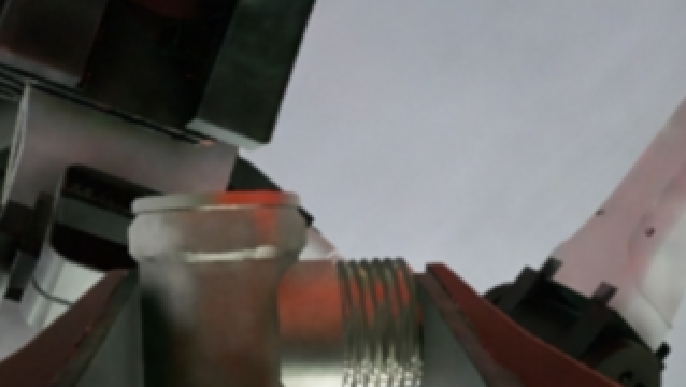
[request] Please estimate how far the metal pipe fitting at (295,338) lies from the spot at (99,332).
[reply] About 29 mm, straight-line.
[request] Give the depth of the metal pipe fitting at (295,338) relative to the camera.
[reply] Estimated at 133 mm.
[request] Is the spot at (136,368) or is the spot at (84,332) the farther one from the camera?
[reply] The spot at (136,368) is further away.
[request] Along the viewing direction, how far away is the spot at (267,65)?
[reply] About 233 mm.
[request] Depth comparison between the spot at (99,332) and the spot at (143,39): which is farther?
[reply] The spot at (143,39) is the more distant one.
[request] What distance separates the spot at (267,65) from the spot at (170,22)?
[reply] They're about 33 mm apart.
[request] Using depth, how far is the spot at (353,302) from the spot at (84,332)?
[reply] Best guess: 40 mm.
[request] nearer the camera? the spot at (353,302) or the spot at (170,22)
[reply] The spot at (353,302) is nearer.
